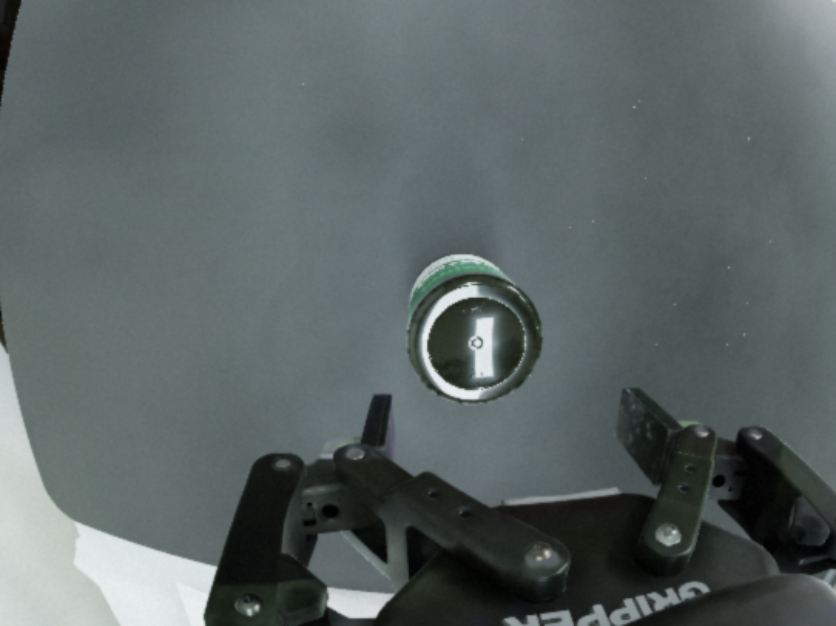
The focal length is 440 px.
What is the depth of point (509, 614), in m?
0.061
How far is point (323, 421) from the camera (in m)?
0.334
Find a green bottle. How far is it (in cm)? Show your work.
Position in the image: (468, 343)
Edges: (407, 328), (541, 328)
Apparent size = 541 - 407 = 134 px
Physical size: about 6.1 cm
Distance from the camera = focal length * physical size / apparent size = 440 * 6.1 / 134 = 20.0 cm
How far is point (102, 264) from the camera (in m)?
0.296
